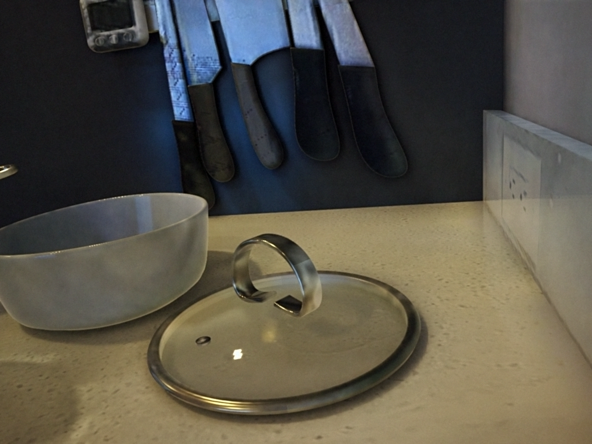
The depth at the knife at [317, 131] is 56.4cm.
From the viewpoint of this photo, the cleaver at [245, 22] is 55.1cm away.
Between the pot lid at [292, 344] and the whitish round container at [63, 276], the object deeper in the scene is the whitish round container.
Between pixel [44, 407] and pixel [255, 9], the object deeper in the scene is pixel [255, 9].
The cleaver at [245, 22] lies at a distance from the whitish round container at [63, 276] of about 36.7cm.
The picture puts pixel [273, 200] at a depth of 62.1cm.
